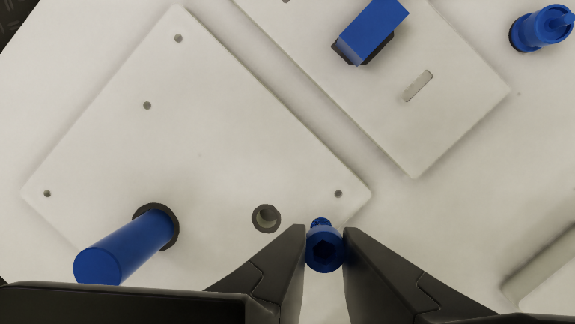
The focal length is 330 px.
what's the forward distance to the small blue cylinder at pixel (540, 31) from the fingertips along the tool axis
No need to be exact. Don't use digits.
four centimetres

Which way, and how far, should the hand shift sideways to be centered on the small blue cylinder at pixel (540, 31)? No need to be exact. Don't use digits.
right eight centimetres

